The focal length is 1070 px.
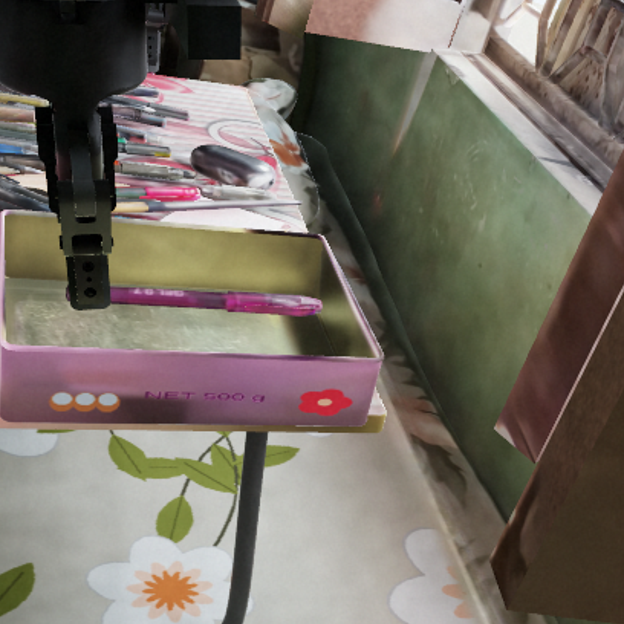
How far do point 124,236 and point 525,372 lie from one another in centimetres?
29.4

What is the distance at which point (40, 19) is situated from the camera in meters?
0.510

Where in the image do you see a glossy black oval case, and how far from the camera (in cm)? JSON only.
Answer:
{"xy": [214, 167], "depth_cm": 92.5}

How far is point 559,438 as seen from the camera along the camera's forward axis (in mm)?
435

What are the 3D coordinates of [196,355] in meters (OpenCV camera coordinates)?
(-0.063, 0.024, 0.591)

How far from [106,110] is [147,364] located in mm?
135

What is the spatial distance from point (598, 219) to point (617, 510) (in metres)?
0.163

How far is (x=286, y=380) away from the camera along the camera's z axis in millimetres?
614

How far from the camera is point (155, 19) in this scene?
102.2 cm

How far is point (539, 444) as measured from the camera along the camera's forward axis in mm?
562

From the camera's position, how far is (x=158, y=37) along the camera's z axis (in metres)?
1.052

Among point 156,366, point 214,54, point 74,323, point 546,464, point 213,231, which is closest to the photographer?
point 546,464

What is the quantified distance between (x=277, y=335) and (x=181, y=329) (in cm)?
6.4

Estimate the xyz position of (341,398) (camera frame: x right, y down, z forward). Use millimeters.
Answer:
(18, 51, 630)

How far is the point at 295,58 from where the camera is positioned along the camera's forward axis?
1872 millimetres

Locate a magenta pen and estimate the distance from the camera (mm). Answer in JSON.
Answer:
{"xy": [190, 297], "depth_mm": 633}

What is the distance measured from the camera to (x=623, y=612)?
17.92 inches

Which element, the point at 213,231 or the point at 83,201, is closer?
the point at 83,201

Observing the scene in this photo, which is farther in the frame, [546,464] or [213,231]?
[213,231]
